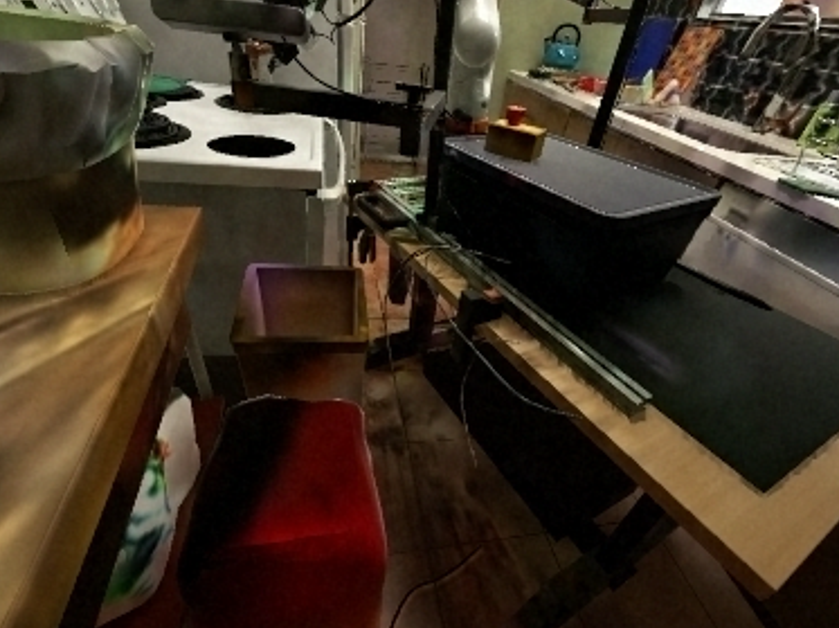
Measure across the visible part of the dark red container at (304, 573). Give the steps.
True size ≈ 17.2 cm
Opposite edges: (178, 566), (384, 578)
Size in pixels = √((384 − 178)² + (578 − 566)²) = 206 px
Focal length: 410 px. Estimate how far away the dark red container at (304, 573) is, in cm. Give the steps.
Distance = focal length × true size / size in pixels = 410 × 17.2 / 206 = 34.2 cm
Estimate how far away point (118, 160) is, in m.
0.430
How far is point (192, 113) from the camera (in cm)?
103.3
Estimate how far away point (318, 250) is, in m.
0.899
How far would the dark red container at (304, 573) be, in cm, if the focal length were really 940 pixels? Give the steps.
Distance = focal length × true size / size in pixels = 940 × 17.2 / 206 = 78.5 cm
